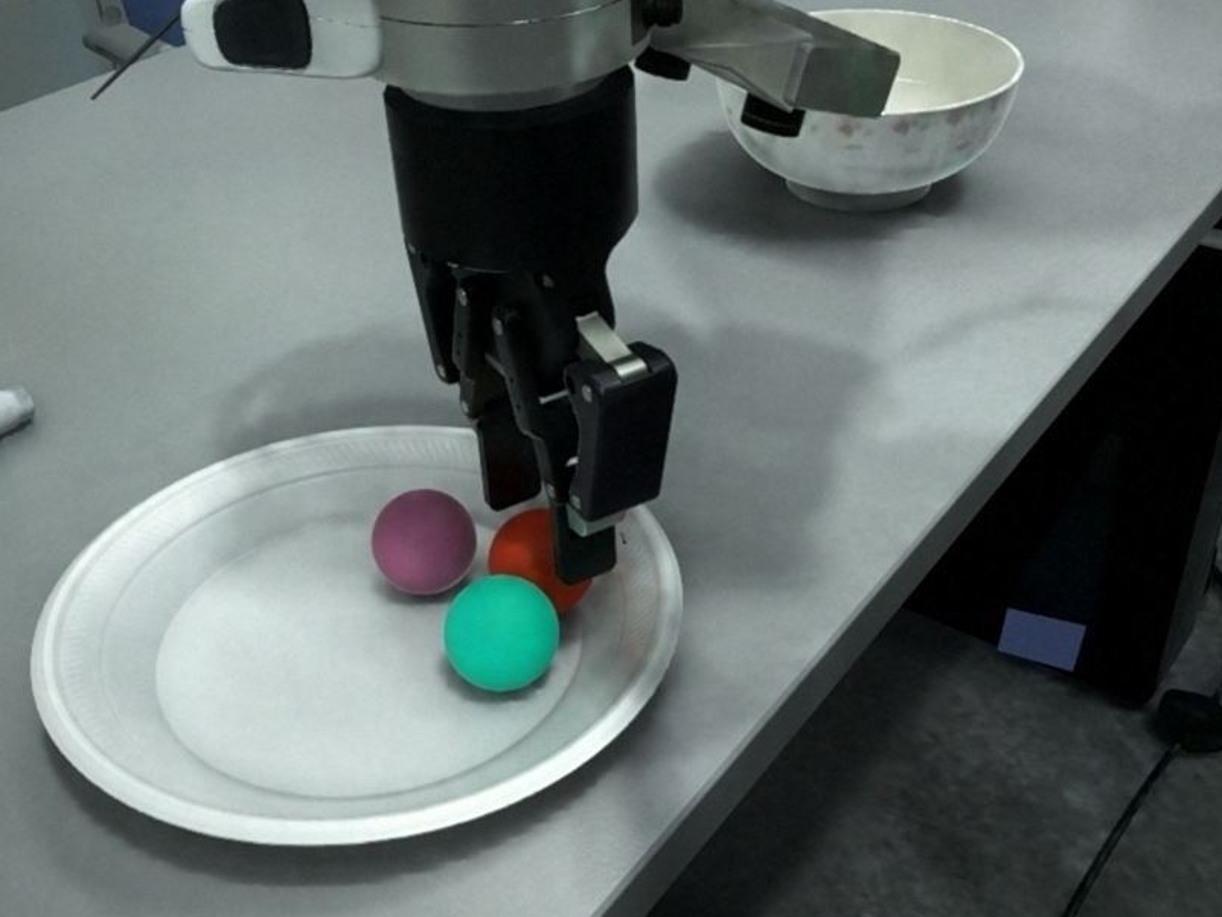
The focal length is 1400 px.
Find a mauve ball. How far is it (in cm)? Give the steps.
Pixel: (412, 532)
Endpoints: (370, 541), (476, 541)
Size in pixels = 476 - 370 = 106 px
True size ≈ 3.9 cm
Depth = focal length · true size / size in pixels = 1400 · 3.9 / 106 = 51.5 cm
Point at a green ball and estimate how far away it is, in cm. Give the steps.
Pixel: (511, 643)
Endpoints: (460, 674), (542, 592)
Size in pixels = √((542 - 460)² + (674 - 592)²) = 116 px
True size ≈ 3.9 cm
Depth = focal length · true size / size in pixels = 1400 · 3.9 / 116 = 47.1 cm
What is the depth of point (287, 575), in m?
0.548
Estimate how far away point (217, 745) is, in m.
0.473
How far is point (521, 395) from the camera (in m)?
0.445
